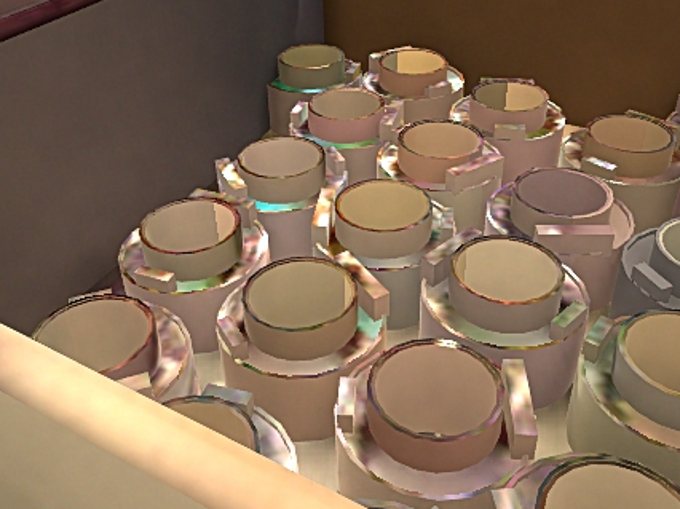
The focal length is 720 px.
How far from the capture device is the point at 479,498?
0.612 feet

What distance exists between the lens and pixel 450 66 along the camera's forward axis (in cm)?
42.2

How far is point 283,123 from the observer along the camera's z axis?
1.304 feet

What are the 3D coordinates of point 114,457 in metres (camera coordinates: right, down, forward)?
(-0.029, 0.026, 0.096)

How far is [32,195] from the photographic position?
0.845 feet

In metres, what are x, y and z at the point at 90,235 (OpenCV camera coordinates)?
(-0.100, -0.008, 0.291)

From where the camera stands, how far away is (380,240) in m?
0.261

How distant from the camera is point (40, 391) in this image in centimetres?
10.0

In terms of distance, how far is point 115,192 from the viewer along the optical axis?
11.73 inches

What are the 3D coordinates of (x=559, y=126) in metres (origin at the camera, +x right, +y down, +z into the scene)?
(0.105, -0.061, 0.343)

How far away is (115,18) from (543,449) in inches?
8.46

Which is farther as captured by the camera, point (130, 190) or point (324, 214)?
point (130, 190)

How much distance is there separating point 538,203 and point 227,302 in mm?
137

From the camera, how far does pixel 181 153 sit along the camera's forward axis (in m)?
0.333

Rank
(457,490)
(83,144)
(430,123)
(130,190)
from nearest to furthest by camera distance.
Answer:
(457,490) → (83,144) → (130,190) → (430,123)

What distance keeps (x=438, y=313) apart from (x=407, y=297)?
0.086 ft

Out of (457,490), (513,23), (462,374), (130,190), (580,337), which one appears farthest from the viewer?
(513,23)

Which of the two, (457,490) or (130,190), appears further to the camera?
(130,190)

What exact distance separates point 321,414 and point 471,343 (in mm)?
52

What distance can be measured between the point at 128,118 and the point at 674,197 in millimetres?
230

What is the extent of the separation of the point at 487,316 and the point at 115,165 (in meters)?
0.161

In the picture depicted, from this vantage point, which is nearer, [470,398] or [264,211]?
[470,398]

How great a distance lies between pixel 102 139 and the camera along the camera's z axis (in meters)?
0.282
